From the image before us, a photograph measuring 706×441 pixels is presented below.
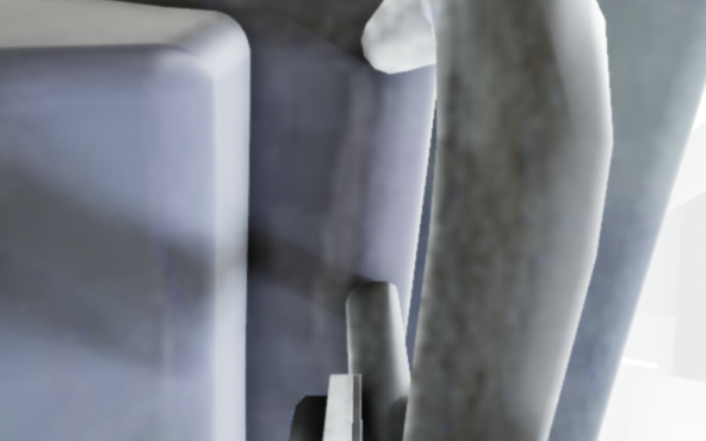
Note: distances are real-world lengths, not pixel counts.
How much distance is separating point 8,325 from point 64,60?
52 millimetres

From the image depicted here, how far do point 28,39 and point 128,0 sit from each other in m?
0.042

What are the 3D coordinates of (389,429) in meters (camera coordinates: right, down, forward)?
(0.007, 0.041, 0.129)

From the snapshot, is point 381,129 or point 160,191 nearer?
point 160,191

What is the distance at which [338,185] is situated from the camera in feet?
0.523

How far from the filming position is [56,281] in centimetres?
12.4

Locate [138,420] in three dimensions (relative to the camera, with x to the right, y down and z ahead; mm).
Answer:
(-47, 44, 146)

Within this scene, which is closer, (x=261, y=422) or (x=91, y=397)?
(x=91, y=397)

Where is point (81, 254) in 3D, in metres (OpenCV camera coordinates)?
(-0.051, 0.006, 0.124)

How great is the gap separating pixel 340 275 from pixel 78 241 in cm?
6.8

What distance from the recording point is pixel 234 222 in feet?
0.505

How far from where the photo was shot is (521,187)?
4.8 centimetres

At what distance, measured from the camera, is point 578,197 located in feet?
0.159

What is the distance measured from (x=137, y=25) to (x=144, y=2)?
0.024 meters

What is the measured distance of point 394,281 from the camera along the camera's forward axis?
172 millimetres

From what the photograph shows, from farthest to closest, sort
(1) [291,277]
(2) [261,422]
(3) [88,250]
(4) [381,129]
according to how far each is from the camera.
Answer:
(2) [261,422] > (1) [291,277] > (4) [381,129] > (3) [88,250]

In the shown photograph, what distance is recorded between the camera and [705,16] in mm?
169

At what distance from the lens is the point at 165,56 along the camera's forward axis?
0.383 ft

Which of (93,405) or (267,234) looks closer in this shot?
(93,405)

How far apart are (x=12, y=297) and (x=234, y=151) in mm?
53

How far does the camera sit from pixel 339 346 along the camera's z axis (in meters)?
0.177

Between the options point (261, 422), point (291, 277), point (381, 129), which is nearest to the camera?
point (381, 129)
